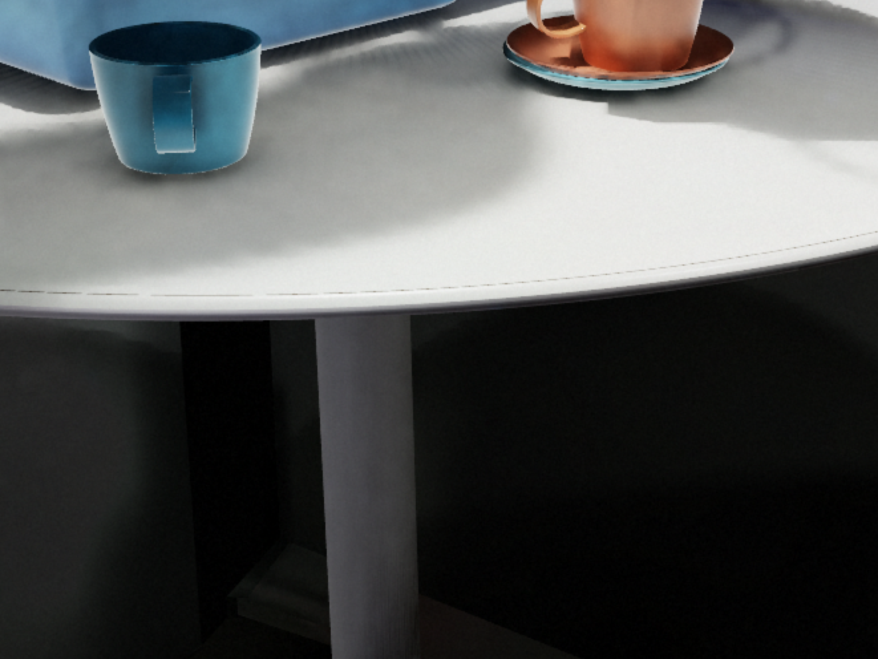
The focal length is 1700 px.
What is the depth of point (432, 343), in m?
2.04
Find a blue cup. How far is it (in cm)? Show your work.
Position in the image: (162, 100)
Endpoints: (98, 97), (257, 97)
Size in the image = 257 - 98 = 159 px
True size ≈ 5.3 cm
Depth = focal length × true size / size in the image = 1700 × 5.3 / 159 = 56.7 cm
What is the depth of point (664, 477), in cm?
191.9
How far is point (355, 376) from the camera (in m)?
0.98
